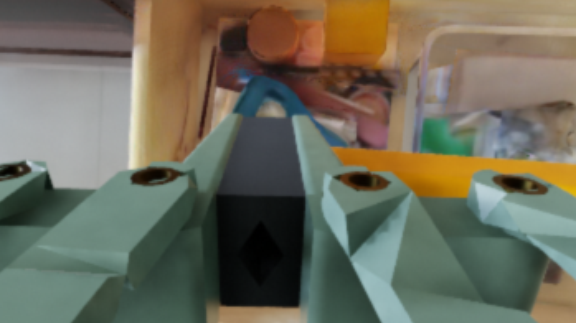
Operator: How far does the camera sit from the small orange box @ (344, 33)? Tell me briefly.
Robot: Around 0.316 m.
Operator: Is the camera more than 0.1 m away from the surface at (495, 73)?
Robot: yep
Operator: For this image, determine the depth of the surface at (297, 135). Tell me briefly.
Robot: 0.083 m or so.
Operator: How far away does the surface at (459, 134) sit from the point where this was shot? Tell me briefly.
Robot: Looks like 0.329 m.
Operator: I want to know how far the surface at (489, 51) is from the camera. Tell me briefly.
Robot: Looks like 0.311 m.
Operator: the depth at the surface at (304, 2)? Tell me briefly.
Robot: Around 0.354 m.
Operator: If I drew a straight line from the surface at (459, 134) to the small orange box @ (344, 33), how long would it be? Tell me briefly.
Robot: Approximately 0.134 m.
Operator: Estimate depth: the surface at (294, 317). Tell me briefly.
Robot: Approximately 0.297 m.
